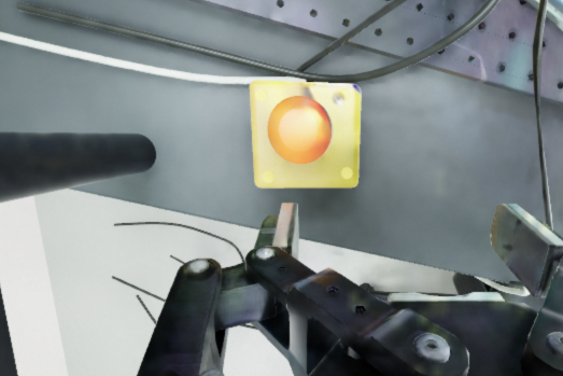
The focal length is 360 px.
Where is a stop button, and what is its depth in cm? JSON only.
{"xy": [318, 149], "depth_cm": 20.8}
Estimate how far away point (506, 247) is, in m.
0.145
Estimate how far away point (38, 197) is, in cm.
102.6
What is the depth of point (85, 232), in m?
1.049
